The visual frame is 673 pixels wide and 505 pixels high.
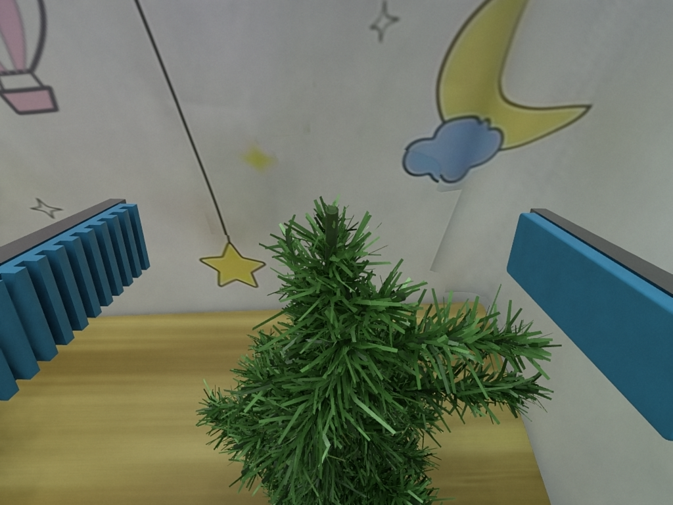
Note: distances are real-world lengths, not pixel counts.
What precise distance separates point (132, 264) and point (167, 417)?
0.46m

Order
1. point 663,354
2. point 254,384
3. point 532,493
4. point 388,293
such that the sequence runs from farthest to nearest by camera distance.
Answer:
point 532,493
point 254,384
point 388,293
point 663,354

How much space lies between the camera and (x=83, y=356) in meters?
0.50

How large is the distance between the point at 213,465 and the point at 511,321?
16.76 inches

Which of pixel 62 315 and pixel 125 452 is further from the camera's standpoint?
pixel 125 452

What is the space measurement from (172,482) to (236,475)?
7.2cm

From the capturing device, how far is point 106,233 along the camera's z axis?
71 mm

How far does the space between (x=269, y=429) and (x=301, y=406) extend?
3.3 centimetres

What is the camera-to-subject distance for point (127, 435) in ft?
1.44

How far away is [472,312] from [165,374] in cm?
48.3

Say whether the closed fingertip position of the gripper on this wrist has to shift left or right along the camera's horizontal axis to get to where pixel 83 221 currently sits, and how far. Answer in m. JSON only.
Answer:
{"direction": "left", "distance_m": 0.048}

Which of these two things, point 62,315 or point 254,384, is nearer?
point 62,315

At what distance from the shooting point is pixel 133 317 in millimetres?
543

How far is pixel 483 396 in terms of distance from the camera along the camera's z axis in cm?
14.5

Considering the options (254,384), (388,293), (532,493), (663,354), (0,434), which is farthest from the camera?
(0,434)

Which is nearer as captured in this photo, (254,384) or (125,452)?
(254,384)

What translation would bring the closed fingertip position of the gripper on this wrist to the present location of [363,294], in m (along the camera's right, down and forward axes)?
(0.010, 0.017, 0.026)

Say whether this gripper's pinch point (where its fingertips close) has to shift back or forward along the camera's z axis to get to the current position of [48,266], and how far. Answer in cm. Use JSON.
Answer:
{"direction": "back", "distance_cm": 3.0}

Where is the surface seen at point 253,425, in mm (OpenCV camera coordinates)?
(-47, 98, 201)

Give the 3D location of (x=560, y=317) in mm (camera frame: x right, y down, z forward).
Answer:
(43, 12, 68)

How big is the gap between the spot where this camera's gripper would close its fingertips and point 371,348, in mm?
42

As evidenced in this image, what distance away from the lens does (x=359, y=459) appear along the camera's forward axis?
20.0 centimetres

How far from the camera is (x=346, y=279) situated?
11.1 cm

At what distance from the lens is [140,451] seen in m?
0.43

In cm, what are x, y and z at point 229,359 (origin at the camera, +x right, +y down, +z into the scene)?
(-15.1, 15.1, 50.4)

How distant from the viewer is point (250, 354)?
0.51 m

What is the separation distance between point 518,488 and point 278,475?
0.34m
